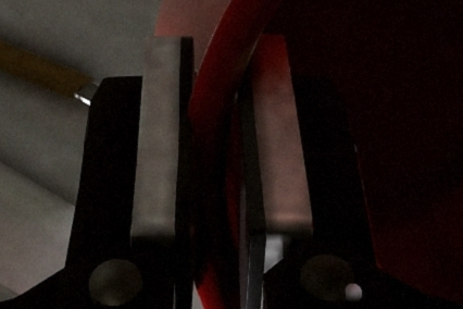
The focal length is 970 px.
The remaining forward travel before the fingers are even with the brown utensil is 18.7 cm.
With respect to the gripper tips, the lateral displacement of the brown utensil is 4.8 cm to the left.
